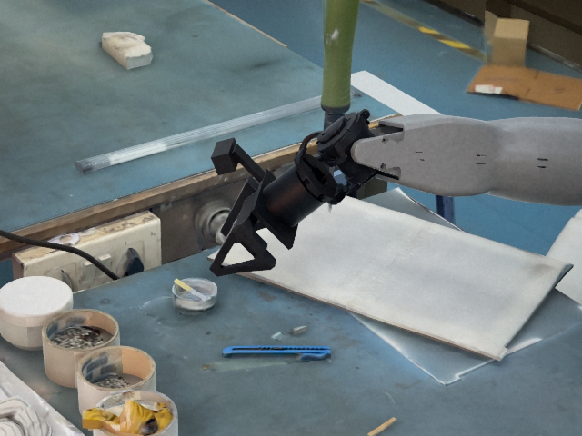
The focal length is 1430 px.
1. The spot at x=373, y=93 vs the spot at x=580, y=326, which is nearer the lens?
the spot at x=580, y=326
2. The ribbed plastic rod at x=135, y=149 vs the blue utility knife at x=299, y=355, which is nearer the lens?
the blue utility knife
3. The spot at x=396, y=272 vs the spot at x=477, y=219, which is nearer the lens?
the spot at x=396, y=272
4. Work out how far the blue utility knife at x=299, y=355 is from the spot at x=580, y=326.
1.2 ft
